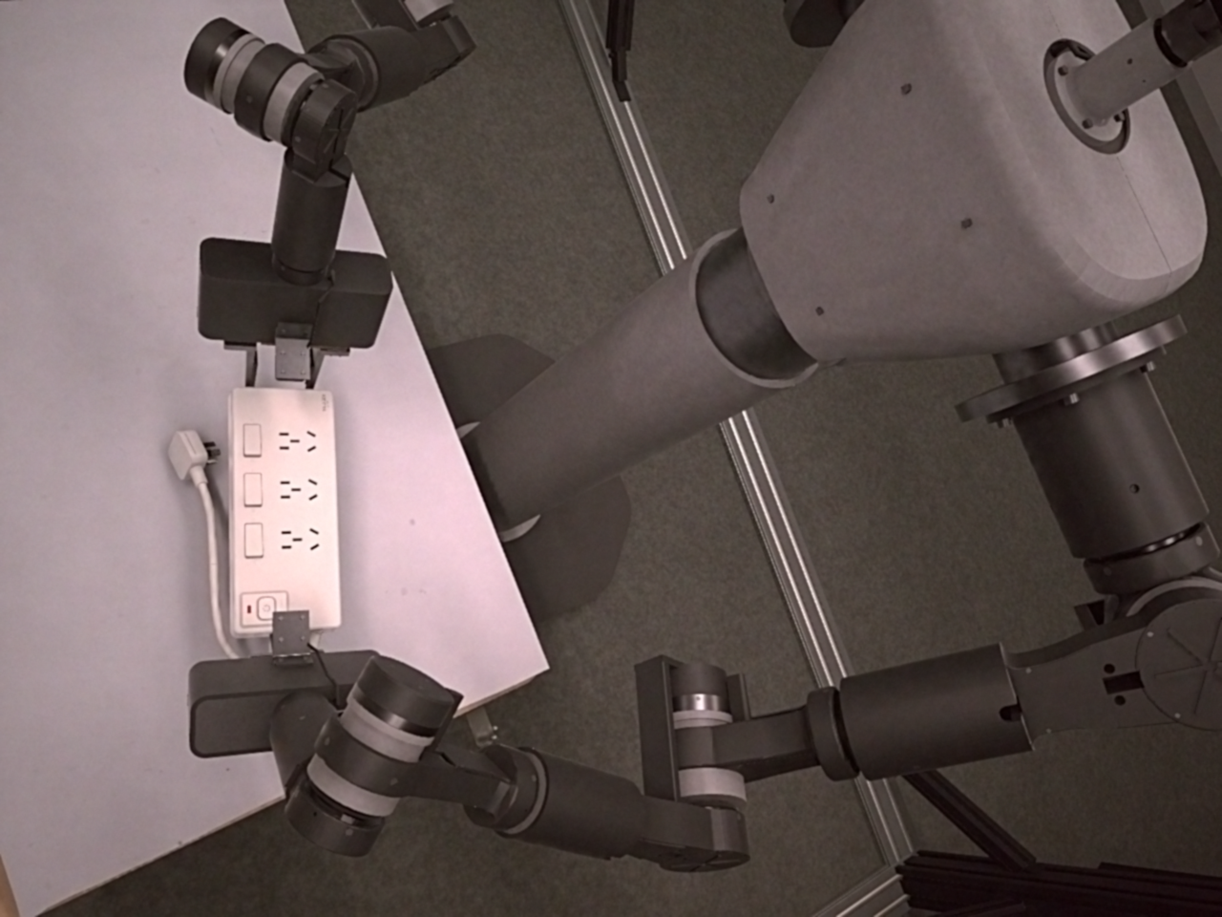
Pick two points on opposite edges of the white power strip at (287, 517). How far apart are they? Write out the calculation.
Real span ≈ 9.0 cm
Edge pixels: (229, 518), (337, 517)
Apparent span = √((337 - 229)² + (518 - 517)²) = 108 px
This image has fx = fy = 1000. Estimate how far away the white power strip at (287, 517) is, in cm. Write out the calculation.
Depth = focal length · real span / apparent span = 1000 · 9.0 / 108 = 83.3 cm
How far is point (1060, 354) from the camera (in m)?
0.751
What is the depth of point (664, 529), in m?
1.919
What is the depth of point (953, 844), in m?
2.055
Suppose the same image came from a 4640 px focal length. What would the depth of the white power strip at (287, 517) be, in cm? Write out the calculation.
Depth = focal length · real span / apparent span = 4640 · 9.0 / 108 = 386.7 cm
